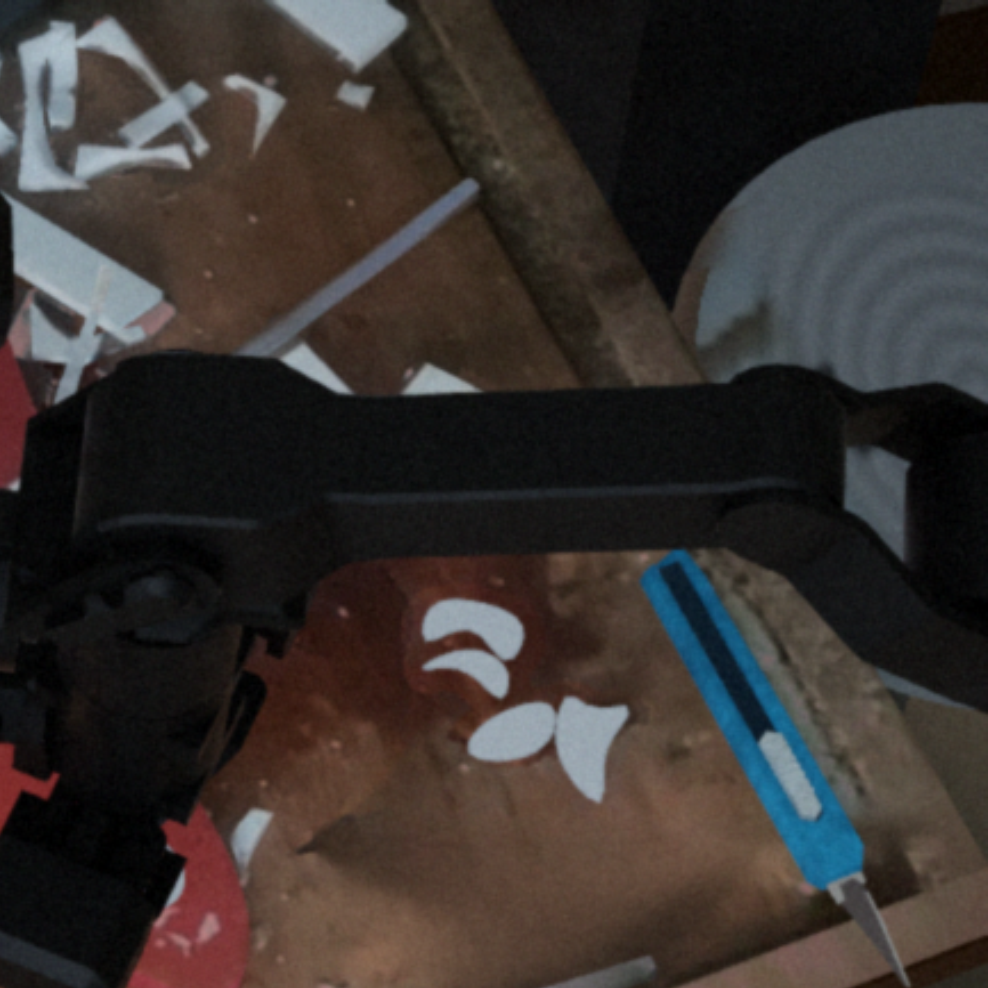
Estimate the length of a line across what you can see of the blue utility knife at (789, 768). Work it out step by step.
Real size ≈ 2.3 cm
Endpoints: (755, 789), (811, 756)
Size in pixels = √((811 − 755)² + (789 − 756)²) = 65 px
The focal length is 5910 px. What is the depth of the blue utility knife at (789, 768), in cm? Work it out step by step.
Distance = focal length × real size ÷ size in pixels = 5910 × 2.3 ÷ 65 = 209.1 cm
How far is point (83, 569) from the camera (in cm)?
179.7
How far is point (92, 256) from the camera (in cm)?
217.0
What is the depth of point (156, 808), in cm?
192.0
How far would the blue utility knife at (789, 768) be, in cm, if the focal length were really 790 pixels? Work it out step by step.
Distance = focal length × real size ÷ size in pixels = 790 × 2.3 ÷ 65 = 28.0 cm
